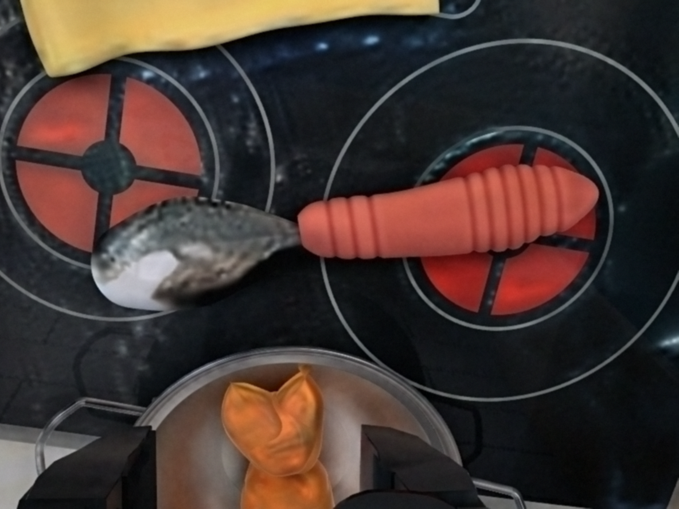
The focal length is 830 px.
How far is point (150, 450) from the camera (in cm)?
17.1
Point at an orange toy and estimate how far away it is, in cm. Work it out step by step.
Position in the image: (288, 425)
Opposite edges: (234, 445), (322, 435)
Apparent size = sqrt((322 - 234)**2 + (445 - 435)**2) = 89 px
Real size ~ 2.5 cm
Distance from the camera = focal length * real size / apparent size = 830 * 2.5 / 89 = 23.3 cm
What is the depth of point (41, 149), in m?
0.228
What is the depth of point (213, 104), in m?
0.225
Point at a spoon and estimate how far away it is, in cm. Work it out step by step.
Position in the image: (146, 250)
Opposite edges: (91, 270), (588, 178)
Apparent size = sqrt((588 - 91)**2 + (270 - 178)**2) = 505 px
Real size ~ 13.8 cm
Distance from the camera = focal length * real size / apparent size = 830 * 13.8 / 505 = 22.7 cm
